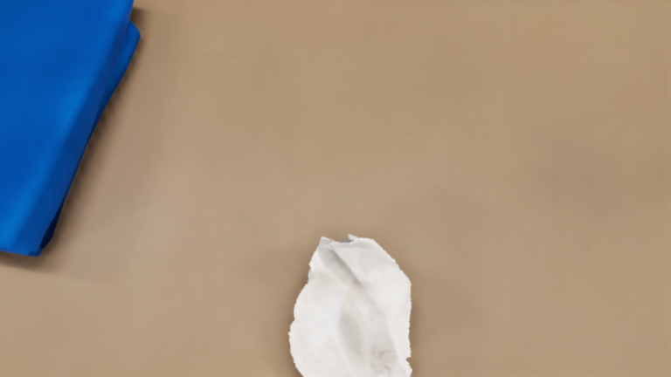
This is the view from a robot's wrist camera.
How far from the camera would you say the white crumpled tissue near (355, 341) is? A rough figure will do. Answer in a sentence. The depth is 26 cm.
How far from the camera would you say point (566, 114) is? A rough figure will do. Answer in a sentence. The depth is 33 cm.
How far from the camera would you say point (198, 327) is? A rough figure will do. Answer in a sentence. The depth is 27 cm.
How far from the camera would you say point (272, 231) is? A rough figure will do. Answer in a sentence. The depth is 29 cm.
